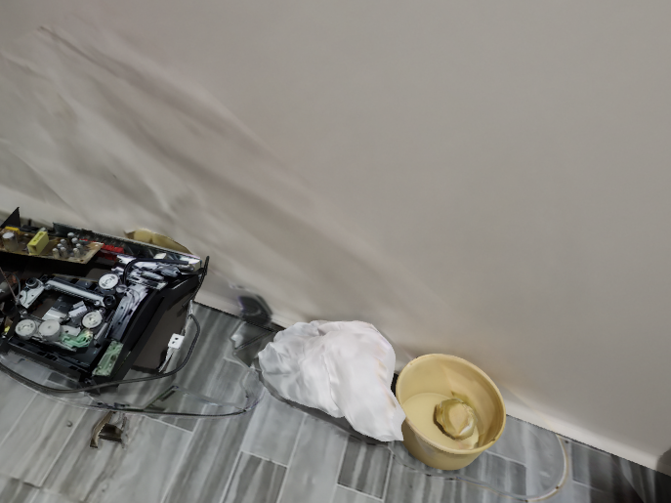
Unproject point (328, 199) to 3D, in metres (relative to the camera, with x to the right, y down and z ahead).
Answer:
(-0.009, -0.067, 0.914)

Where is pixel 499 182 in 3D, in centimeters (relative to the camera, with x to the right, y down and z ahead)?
(19.5, -8.3, 84.4)

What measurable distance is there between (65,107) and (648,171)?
0.718 m

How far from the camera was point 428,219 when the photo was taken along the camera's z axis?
35.42 inches

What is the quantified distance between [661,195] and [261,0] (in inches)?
19.69

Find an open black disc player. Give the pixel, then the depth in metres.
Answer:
(123, 314), 0.908 metres

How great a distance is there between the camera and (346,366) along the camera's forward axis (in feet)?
3.008

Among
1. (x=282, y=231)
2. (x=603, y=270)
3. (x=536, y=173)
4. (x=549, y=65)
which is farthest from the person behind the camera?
(x=282, y=231)

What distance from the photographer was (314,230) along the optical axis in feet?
3.119

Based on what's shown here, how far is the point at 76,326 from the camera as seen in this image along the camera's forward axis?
0.919 meters

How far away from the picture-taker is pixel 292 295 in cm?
103.9

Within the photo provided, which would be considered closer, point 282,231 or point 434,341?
point 282,231

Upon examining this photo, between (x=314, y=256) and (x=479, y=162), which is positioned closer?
(x=479, y=162)

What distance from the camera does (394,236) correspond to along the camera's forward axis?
92.9 cm

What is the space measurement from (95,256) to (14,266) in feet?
0.403

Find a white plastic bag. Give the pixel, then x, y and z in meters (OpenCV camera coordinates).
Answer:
(360, 373), at (0.033, 0.159, 0.918)

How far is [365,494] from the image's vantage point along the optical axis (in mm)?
917

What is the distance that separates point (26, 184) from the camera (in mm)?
1015

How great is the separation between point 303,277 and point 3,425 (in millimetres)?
431
